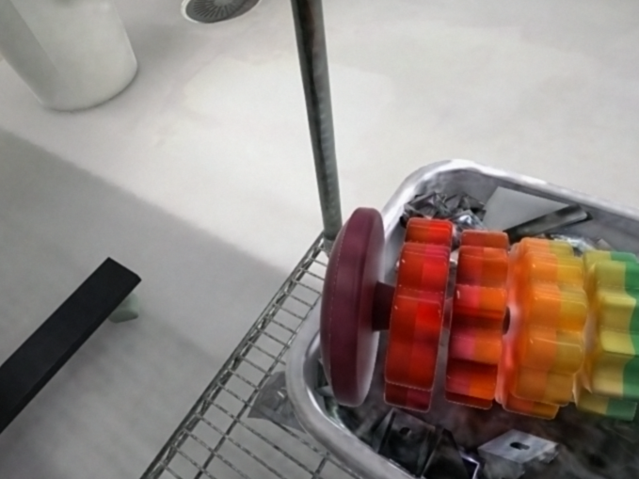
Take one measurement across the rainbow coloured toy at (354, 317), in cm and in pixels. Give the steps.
Real span ≈ 14.1 cm
Endpoints: (341, 404), (371, 208)
Span in pixels = sqrt((371 - 341)^2 + (404 - 208)^2) = 198 px
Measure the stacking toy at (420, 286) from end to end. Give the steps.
Real span ≈ 13.0 cm
Endpoints: (404, 407), (430, 218)
Span in pixels = sqrt((430 - 404)^2 + (407 - 218)^2) = 191 px
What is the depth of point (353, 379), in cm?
29.9
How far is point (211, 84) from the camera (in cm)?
110.0
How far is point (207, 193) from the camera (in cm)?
88.7
